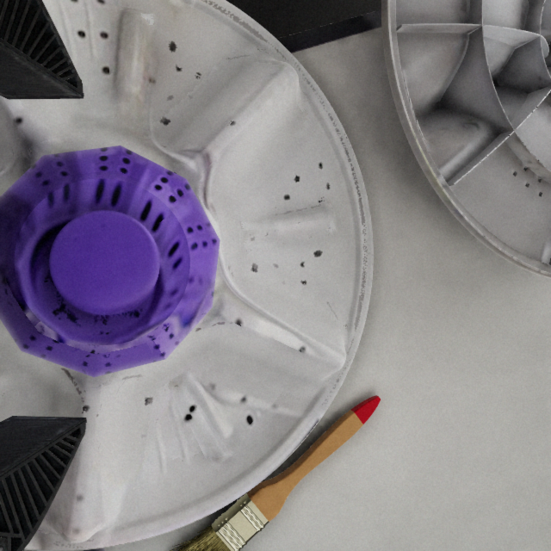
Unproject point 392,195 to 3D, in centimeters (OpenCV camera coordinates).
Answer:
(7.8, -5.4, 34.1)

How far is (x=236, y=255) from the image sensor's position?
0.284m

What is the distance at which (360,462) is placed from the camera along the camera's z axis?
34.3 cm

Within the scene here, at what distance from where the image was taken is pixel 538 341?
384 mm

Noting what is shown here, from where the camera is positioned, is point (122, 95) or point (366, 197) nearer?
point (122, 95)

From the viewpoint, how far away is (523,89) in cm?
32.9

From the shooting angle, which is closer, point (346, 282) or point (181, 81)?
point (181, 81)

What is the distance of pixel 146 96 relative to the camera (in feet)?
0.889

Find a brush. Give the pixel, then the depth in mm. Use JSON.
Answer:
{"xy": [233, 529], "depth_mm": 308}

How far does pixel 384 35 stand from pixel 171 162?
0.136m

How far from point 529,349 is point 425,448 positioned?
0.361ft

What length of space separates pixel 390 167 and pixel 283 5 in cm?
54.6

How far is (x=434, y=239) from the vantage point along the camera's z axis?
0.352m

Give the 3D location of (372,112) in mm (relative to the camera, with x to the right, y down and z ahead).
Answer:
(64, -107, 333)

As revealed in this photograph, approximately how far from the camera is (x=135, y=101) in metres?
0.267

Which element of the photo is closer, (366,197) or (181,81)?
(181,81)

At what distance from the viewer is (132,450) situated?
0.276 meters

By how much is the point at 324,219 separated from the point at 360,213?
0.027m
